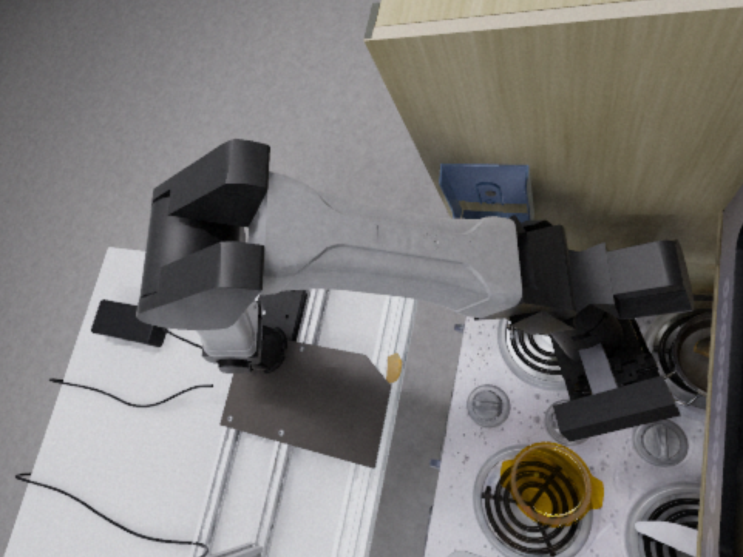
Planning a pinch grasp on the orange pot @ (533, 472): how wide is it?
A. 148mm
B. 87mm
Answer: B.
What distance separates the white utensil @ (660, 529) from the camera?
A. 523mm
B. 142mm
C. 1005mm
D. 272mm
Answer: A.
